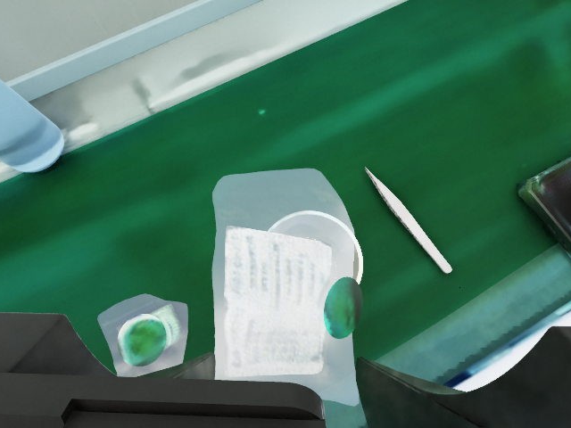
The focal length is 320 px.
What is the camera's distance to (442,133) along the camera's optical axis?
1.027 feet

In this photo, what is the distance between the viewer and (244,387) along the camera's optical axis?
3.8 cm

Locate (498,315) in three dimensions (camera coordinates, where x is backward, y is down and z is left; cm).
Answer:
(-26.6, 8.1, -16.9)

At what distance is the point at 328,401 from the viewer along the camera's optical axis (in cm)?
24.4

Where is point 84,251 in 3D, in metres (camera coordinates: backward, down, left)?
(-0.272, 0.034, 0.178)

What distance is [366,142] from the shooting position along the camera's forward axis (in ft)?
1.013

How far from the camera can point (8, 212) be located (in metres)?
0.281

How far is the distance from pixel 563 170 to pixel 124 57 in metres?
0.421

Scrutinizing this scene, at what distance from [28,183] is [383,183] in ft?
1.092

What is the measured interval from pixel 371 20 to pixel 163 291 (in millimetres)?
348

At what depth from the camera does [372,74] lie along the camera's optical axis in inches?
13.04

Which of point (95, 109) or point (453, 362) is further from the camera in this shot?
point (95, 109)

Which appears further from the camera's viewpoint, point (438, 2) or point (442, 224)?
point (438, 2)

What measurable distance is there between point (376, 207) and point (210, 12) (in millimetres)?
258

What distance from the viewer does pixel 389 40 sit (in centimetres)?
34.4

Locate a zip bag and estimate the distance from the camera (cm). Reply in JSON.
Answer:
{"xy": [275, 288], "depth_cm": 16.0}

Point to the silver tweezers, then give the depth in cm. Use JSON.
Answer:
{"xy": [411, 226], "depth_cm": 28.0}

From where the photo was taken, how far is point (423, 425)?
0.287ft

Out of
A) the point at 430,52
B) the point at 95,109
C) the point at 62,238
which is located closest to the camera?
the point at 62,238
